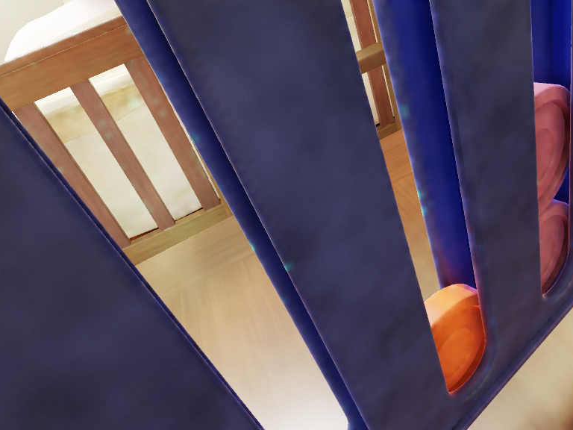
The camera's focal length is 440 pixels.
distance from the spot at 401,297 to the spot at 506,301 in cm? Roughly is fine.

4 cm.

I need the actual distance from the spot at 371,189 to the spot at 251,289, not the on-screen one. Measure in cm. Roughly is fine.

20 cm.

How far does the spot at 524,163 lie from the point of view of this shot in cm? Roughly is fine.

8 cm.

